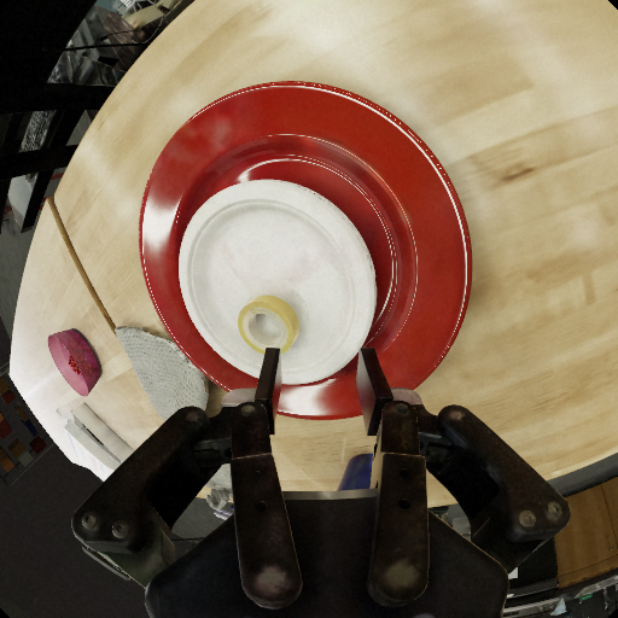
> depth from camera for the white plate at pixel <281, 250>
In metres, please. Leave out the unit.
0.198
> In terms of depth, which comes first from the camera: the pink bowl at pixel <74, 340> or pixel <289, 284>?
pixel <289, 284>
> Which is further into the scene, pixel <606, 198> or pixel <573, 391>?
pixel <573, 391>
> Which of pixel <502, 70> or pixel <221, 491> is the shorter distance from the camera?
pixel <502, 70>
